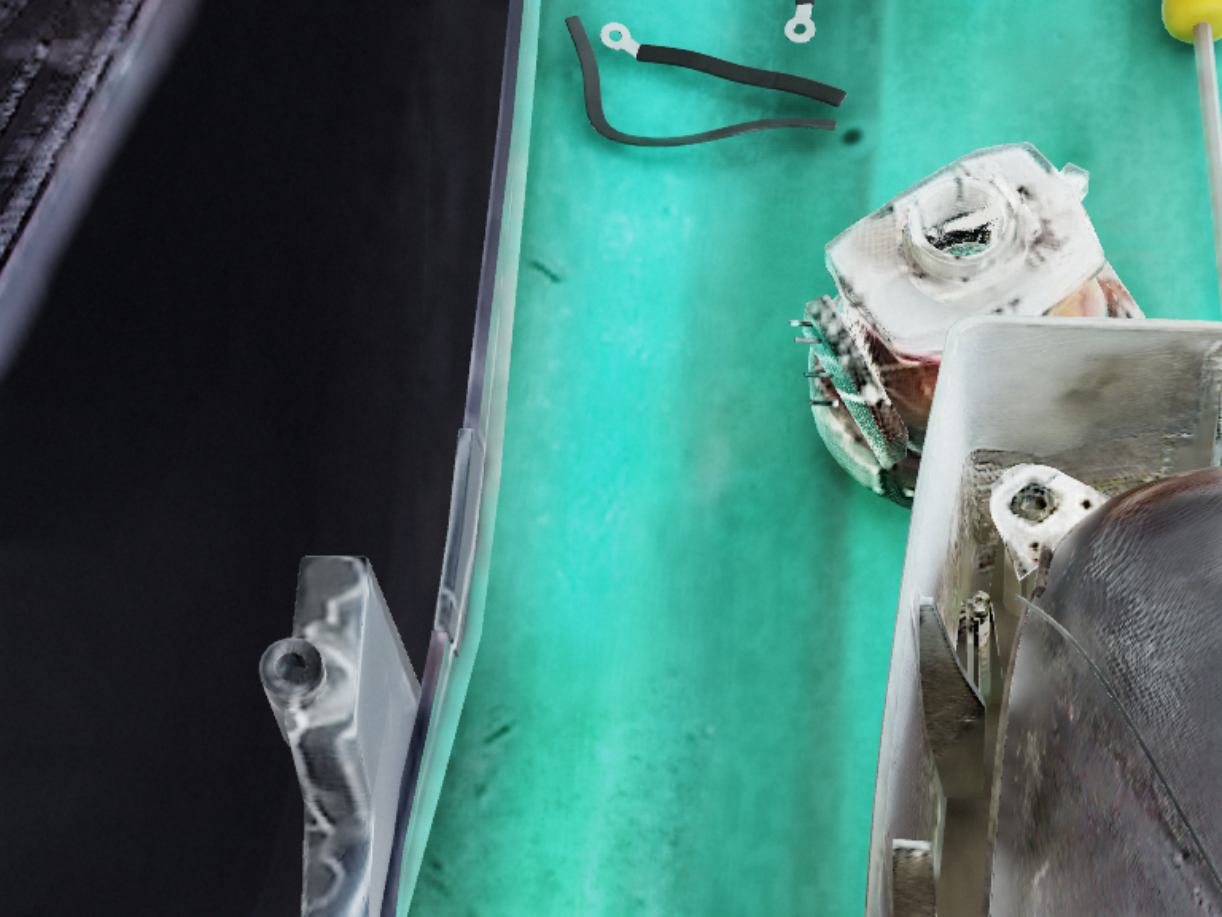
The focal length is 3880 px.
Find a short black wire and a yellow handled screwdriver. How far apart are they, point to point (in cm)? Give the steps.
Short black wire: at (721, 67), depth ≈ 118.3 cm
Yellow handled screwdriver: at (1190, 24), depth ≈ 116.8 cm
Gap across the image ≈ 14.2 cm
Depth gap = 118.3 − 116.8 = 1.5 cm
Total distance = √(gap across the image² + depth gap²) = √(14.2² + 1.5²) = 14.3 cm
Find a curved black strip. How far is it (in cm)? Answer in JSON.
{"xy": [575, 29], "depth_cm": 118.6}
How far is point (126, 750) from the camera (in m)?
1.06
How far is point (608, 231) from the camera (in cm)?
115.9
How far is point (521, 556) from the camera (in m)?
1.10
